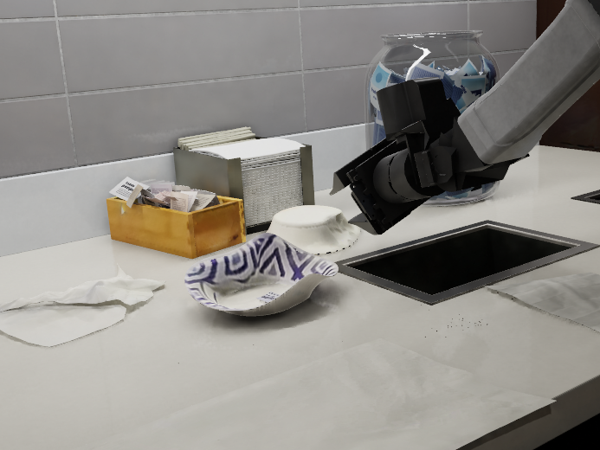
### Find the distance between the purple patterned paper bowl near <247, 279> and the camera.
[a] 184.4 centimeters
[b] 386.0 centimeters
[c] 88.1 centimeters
[c] 88.1 centimeters

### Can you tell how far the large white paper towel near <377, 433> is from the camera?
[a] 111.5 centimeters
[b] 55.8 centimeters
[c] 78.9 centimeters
[b] 55.8 centimeters

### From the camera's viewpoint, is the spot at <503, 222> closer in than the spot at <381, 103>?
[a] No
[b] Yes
[a] No

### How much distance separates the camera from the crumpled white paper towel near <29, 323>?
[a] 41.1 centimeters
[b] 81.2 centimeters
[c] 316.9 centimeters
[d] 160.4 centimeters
[b] 81.2 centimeters

